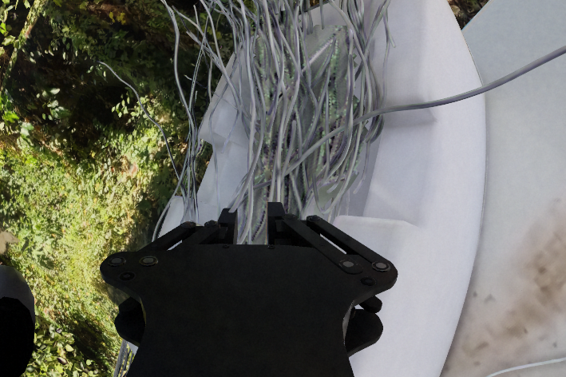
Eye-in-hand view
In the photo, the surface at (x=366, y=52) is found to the right of the gripper.
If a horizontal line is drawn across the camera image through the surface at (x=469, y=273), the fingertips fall above it.
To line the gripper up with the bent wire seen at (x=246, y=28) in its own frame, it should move 0.008 m to the left and 0.124 m up.
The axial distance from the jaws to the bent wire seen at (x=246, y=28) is 0.124 m.
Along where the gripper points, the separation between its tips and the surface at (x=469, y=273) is 0.070 m.
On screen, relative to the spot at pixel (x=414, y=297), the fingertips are higher.
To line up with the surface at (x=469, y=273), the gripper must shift right.
